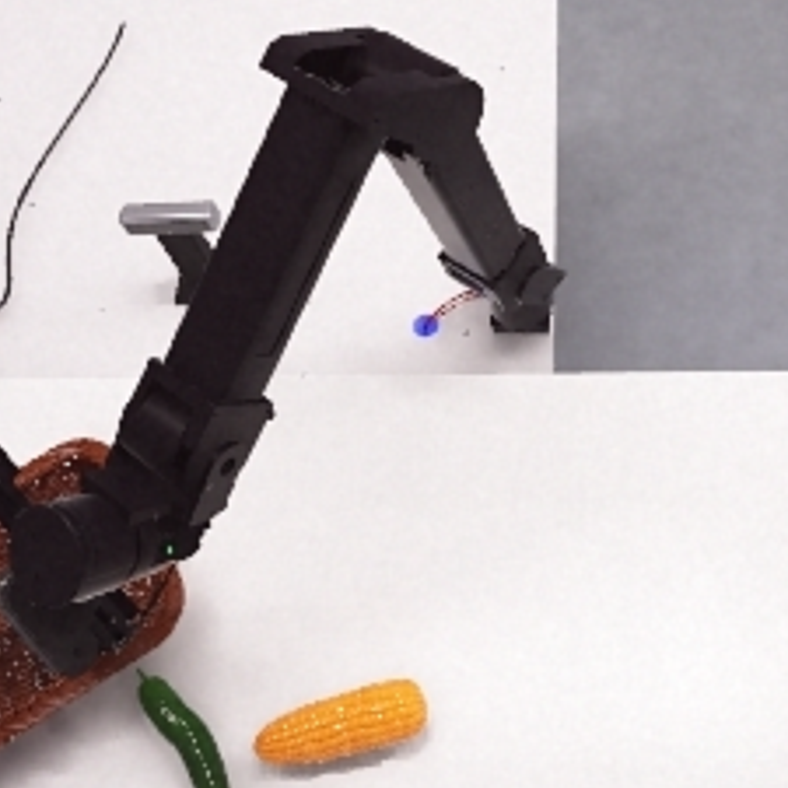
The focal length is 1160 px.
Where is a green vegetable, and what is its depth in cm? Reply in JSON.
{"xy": [190, 737], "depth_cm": 89.2}
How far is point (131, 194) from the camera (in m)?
1.215
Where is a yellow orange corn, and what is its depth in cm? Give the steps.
Pixel: (316, 737)
Opposite edges: (252, 746), (426, 703)
Size in pixels = √((426 - 252)² + (746 - 703)²) = 179 px
Actual size ≈ 13.7 cm
Depth = focal length · actual size / size in pixels = 1160 · 13.7 / 179 = 88.8 cm
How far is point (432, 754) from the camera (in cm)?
88.9
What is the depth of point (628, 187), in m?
2.031
